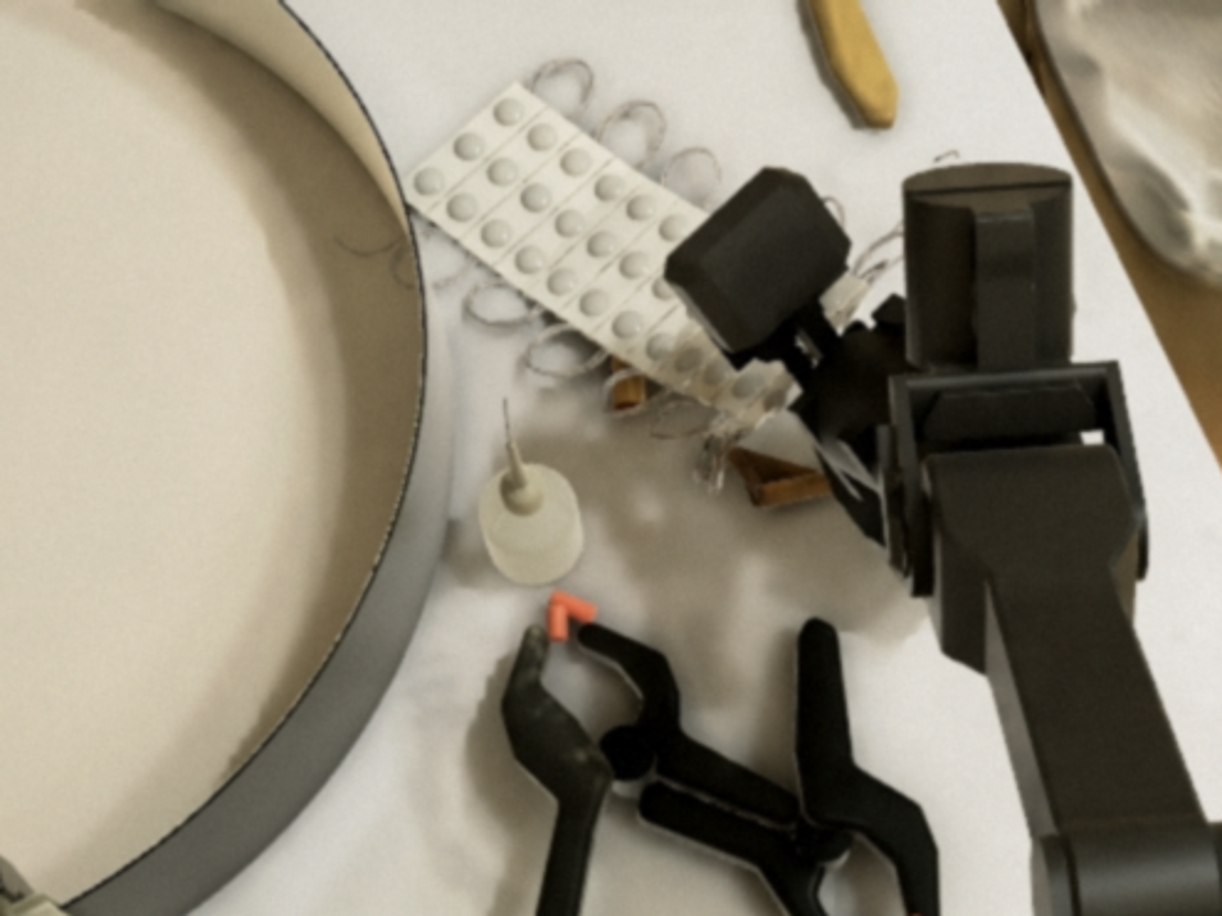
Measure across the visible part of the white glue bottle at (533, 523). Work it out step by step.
Real size ≈ 4.0 cm
Edges: (483, 537), (577, 511)
Apparent size = √((577 - 483)² + (537 - 511)²) = 98 px
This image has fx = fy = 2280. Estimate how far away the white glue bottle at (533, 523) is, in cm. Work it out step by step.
Distance from the camera = focal length · real size / apparent size = 2280 · 4.0 / 98 = 93.1 cm
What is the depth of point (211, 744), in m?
0.95
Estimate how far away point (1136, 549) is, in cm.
70.4
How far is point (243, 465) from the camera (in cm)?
98.9
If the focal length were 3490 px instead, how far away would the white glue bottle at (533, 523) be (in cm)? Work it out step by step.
Distance from the camera = focal length · real size / apparent size = 3490 · 4.0 / 98 = 142.4 cm
